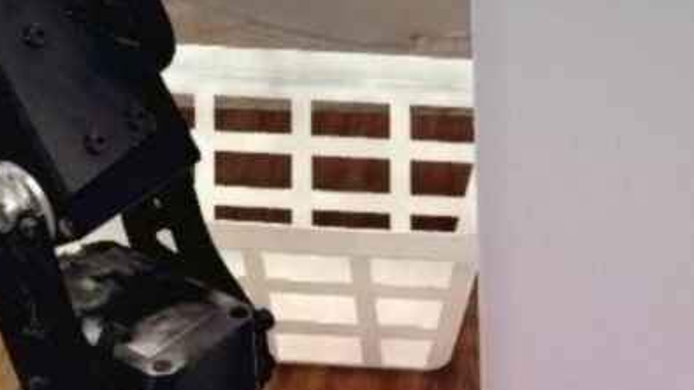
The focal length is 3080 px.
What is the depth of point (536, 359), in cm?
60.8
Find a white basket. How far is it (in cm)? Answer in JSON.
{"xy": [297, 266], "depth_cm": 96.3}
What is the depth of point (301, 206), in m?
0.967
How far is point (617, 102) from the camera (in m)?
0.571
